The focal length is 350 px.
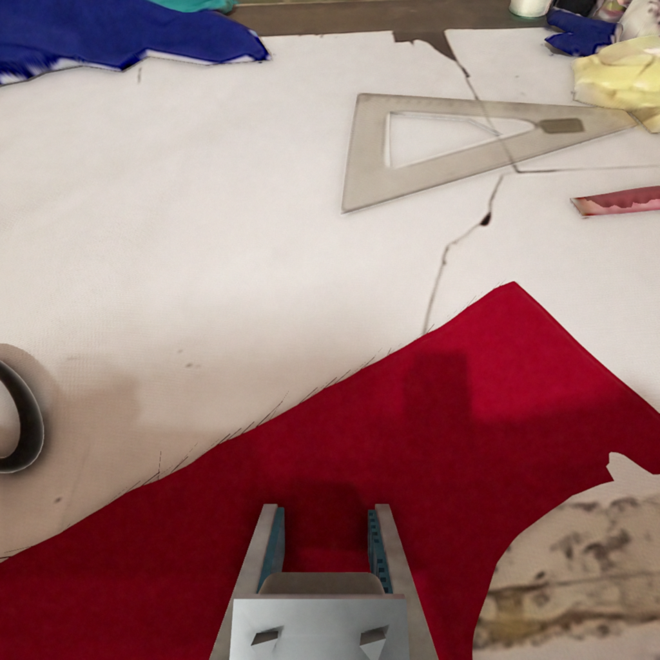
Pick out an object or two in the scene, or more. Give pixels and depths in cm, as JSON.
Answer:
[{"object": "dark blue fabric scrap", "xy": [581, 33], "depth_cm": 39.1}, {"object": "dark metal scissors", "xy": [26, 452], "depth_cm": 16.8}, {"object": "set square", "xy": [513, 118], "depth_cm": 32.7}]

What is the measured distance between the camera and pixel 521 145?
307 mm

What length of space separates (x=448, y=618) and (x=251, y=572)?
88 millimetres

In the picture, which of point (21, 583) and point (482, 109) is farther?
point (482, 109)

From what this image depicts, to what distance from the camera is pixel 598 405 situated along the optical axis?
0.631 feet

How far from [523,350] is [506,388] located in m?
0.03

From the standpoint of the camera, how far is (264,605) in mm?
55

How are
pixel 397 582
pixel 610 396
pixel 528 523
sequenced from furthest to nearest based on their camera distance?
pixel 610 396 > pixel 528 523 > pixel 397 582

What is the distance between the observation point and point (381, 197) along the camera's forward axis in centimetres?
27.2

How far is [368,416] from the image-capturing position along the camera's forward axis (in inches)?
7.39

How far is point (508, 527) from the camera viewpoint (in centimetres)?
16.2

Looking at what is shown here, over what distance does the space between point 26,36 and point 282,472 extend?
49.0cm

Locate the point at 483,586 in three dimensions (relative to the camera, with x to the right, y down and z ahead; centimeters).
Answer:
(6.5, 10.9, 15.1)

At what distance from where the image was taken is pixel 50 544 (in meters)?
0.16

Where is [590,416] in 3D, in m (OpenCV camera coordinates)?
(0.139, 0.046, 0.189)

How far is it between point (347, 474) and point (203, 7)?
22.04 inches

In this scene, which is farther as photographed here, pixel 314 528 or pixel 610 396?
pixel 610 396

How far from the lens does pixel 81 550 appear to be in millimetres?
157
